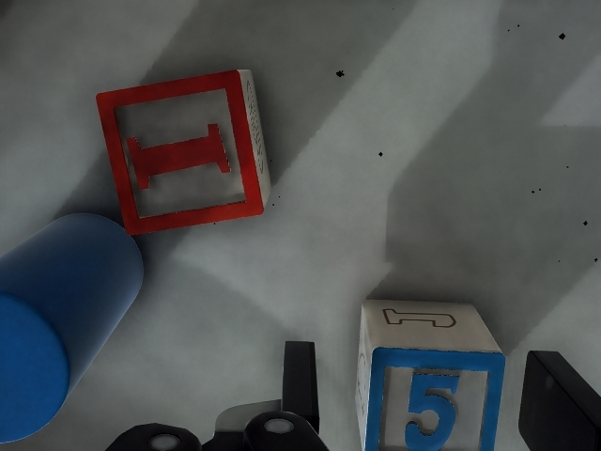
As shown by the wrist cam, the gripper reaches the spot at pixel x=397, y=72 in aim by moving up.
Relative to the jaws, the side-to-side position of the spot at pixel x=397, y=72 is 0.4 centimeters to the left.
For alignment with the spot at pixel x=197, y=20, the direction of travel is left.
The three-part move needed to put the fingertips on the spot at pixel x=178, y=411 is 6.0 centimeters to the left, 1.7 centimeters down and 1.8 centimeters forward.
Viewed through the wrist-mounted camera, the spot at pixel x=197, y=20 is displaced vertically from the gripper's boresight by 8.4 centimeters up.
Projected onto the approach axis, the distance from the fingertips to the spot at pixel x=197, y=20 comes to 1.8 centimeters.
